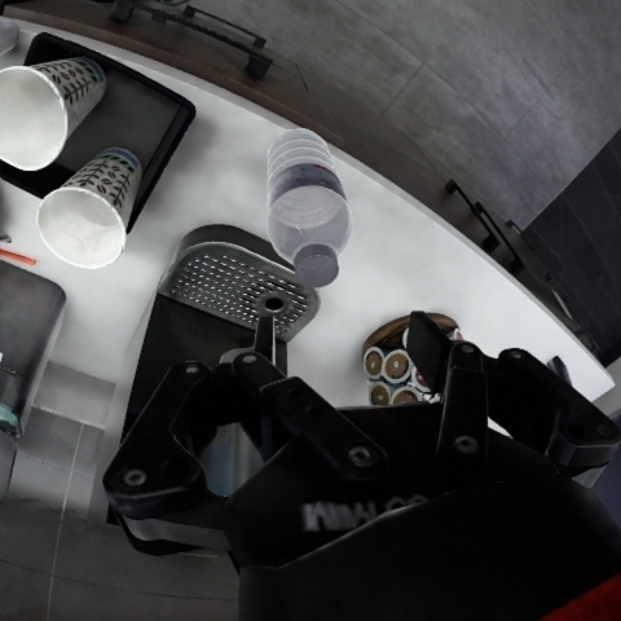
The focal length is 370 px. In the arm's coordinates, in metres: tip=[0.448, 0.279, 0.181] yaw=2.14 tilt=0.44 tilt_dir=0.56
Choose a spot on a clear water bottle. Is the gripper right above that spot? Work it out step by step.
Clear water bottle: at (313, 197)
Where the gripper would land: (320, 218)
Error right in the image ≈ -0.003 m
Error up in the image ≈ 0.008 m
Image right, in the arm's axes = (cos(yaw), sin(yaw)) = (cos(2.14), sin(2.14)) = (-0.539, 0.842)
Image up, in the arm's axes = (-sin(yaw), cos(yaw)) = (-0.842, -0.539)
Move = error right * image right + error up * image up = -0.003 * (-0.539, 0.842) + 0.008 * (-0.842, -0.539) = (-0.005, -0.007) m
Target = tip + move = (0.448, 0.279) + (-0.005, -0.007) = (0.443, 0.272) m
Length of the move = sqrt((-0.005)^2 + (-0.007)^2) = 0.009 m
Lined up (within 0.02 m)? 0.009 < 0.02, so yes
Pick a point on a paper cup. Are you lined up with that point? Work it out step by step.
Paper cup: at (104, 208)
Where the gripper would land: (320, 218)
Error right in the image ≈ -0.216 m
Error up in the image ≈ -0.055 m, after correcting for the viewing angle (in raw pixels, the point is above the landing spot)
Image right, in the arm's axes = (cos(yaw), sin(yaw)) = (cos(2.14), sin(2.14)) = (-0.539, 0.842)
Image up, in the arm's axes = (-sin(yaw), cos(yaw)) = (-0.842, -0.539)
Move = error right * image right + error up * image up = -0.216 * (-0.539, 0.842) + (-0.055) * (-0.842, -0.539) = (0.163, -0.152) m
Target = tip + move = (0.448, 0.279) + (0.163, -0.152) = (0.611, 0.127) m
Length of the move = sqrt(0.163^2 + (-0.152)^2) = 0.223 m
Lined up (within 0.02 m)? 0.223 >= 0.02, so no
